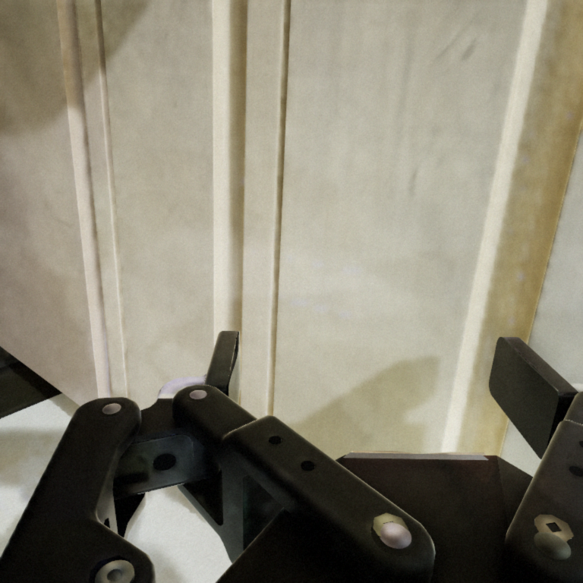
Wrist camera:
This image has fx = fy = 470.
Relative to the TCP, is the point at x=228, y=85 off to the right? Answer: nope
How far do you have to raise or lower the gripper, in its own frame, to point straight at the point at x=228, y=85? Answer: 0.093 meters up
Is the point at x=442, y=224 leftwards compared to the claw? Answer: nope
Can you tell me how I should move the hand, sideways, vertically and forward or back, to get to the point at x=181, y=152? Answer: 0.084 meters left, then 0.059 meters up, then 0.114 meters forward
